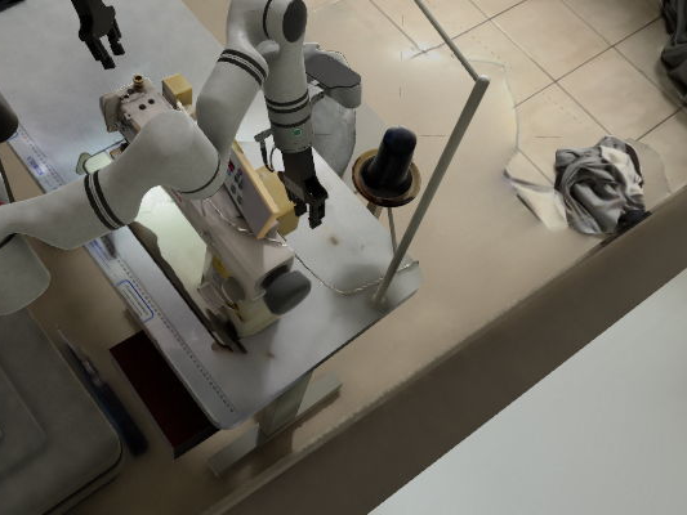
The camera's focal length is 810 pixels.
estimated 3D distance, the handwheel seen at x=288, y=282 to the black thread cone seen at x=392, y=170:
0.28 metres
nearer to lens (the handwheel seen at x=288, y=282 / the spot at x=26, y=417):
The handwheel seen at x=288, y=282
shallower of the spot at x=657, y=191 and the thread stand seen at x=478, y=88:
The thread stand seen at x=478, y=88
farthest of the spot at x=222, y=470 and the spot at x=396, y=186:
The spot at x=222, y=470
